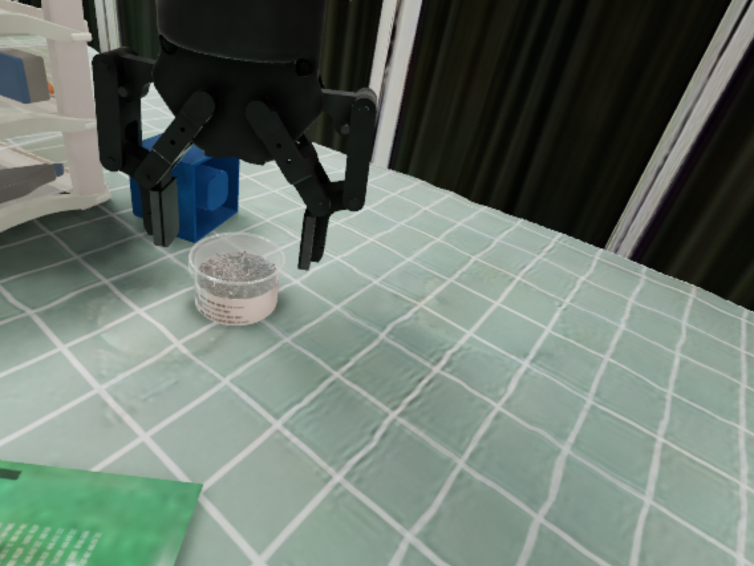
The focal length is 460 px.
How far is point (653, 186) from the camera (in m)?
0.583
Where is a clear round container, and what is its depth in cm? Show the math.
Location: (234, 307)
Edge pixels: (195, 302), (276, 305)
Span in pixels = sqrt((276 - 195)**2 + (305 - 302)**2) = 81 px
Physical span ~ 4.9 cm
Distance from the camera = focal length * physical span / span in pixels = 460 * 4.9 / 81 = 27.8 cm
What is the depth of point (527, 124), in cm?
68.2
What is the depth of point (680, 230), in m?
0.577
